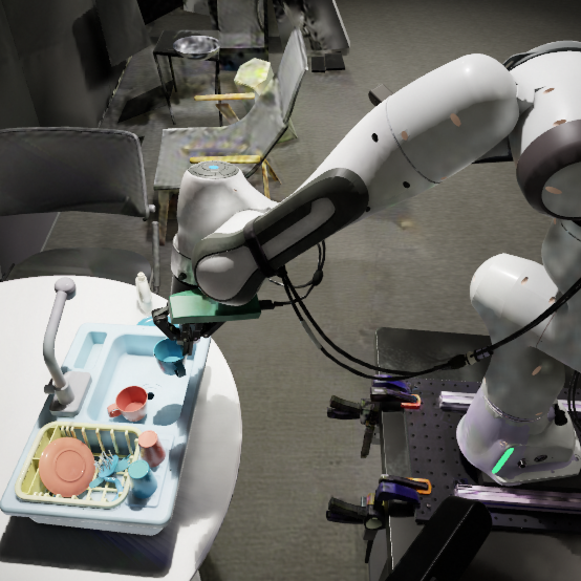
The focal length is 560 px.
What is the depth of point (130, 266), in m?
1.831
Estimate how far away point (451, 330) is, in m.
2.662
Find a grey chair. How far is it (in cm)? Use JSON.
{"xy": [54, 181], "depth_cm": 171.9}
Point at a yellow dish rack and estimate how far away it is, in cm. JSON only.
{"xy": [29, 480], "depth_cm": 91.0}
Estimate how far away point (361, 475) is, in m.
2.126
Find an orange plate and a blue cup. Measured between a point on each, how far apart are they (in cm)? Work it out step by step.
Orange plate: at (56, 464), depth ≈ 91.4 cm
Blue cup: at (176, 363), depth ≈ 94.9 cm
Difference across the image ≈ 24.7 cm
Depth difference = 94.9 − 91.4 = 3.5 cm
Total distance = √(difference across the image² + depth difference²) = √(24.7² + 3.5²) = 24.9 cm
